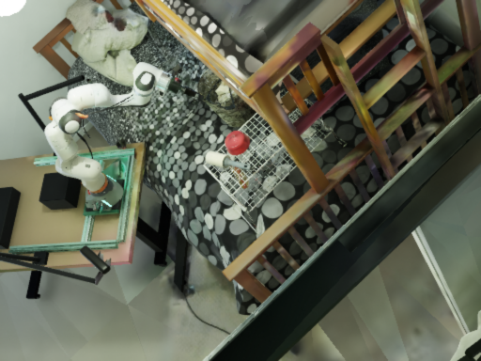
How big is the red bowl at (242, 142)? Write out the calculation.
Physical span ≈ 11.2 cm
Edges: (237, 130), (237, 155)
Apparent span = 155 - 130 = 25 px
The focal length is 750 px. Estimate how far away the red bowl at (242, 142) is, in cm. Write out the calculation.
Distance from the camera = focal length * physical span / apparent span = 750 * 11.2 / 25 = 336.0 cm
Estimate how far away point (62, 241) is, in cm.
407.5
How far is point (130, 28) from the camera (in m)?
4.350
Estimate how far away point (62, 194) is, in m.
4.048
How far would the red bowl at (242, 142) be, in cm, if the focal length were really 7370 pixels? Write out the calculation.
Distance from the camera = focal length * physical span / apparent span = 7370 * 11.2 / 25 = 3301.8 cm
